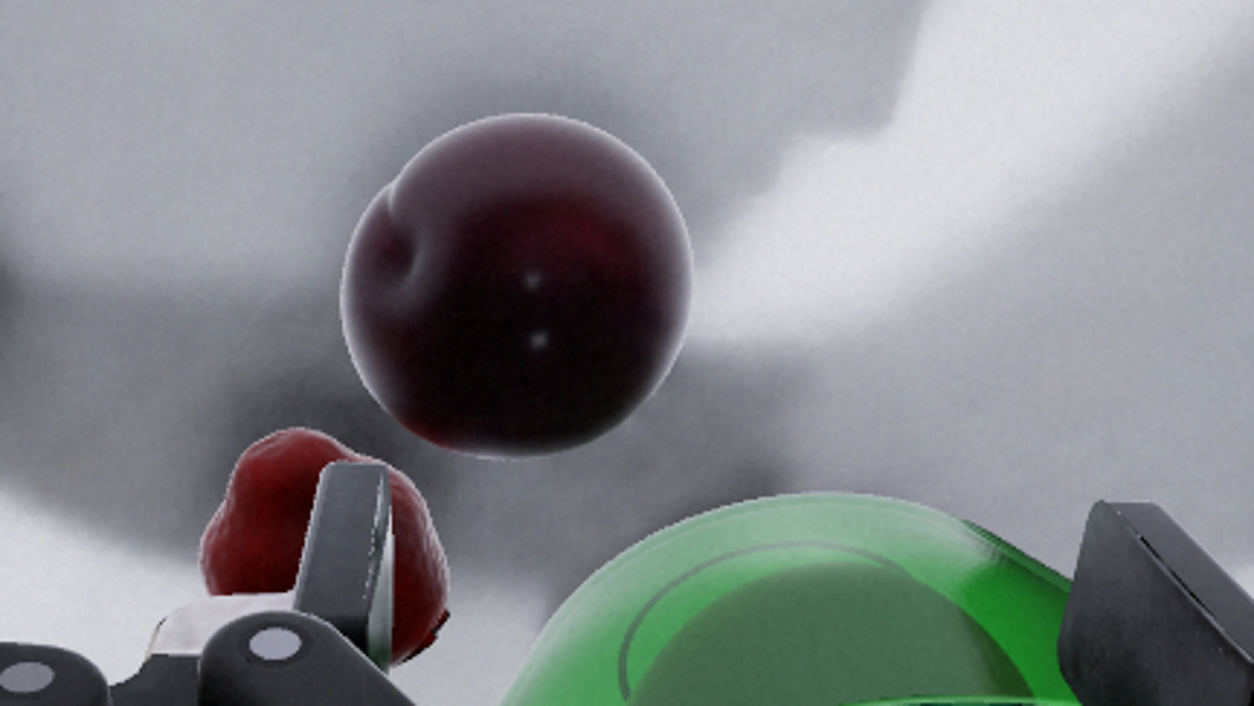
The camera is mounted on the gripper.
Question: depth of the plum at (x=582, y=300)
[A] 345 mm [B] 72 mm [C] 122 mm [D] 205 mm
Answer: [D] 205 mm

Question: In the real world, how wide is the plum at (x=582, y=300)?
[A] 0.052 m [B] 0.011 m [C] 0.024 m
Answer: [A] 0.052 m

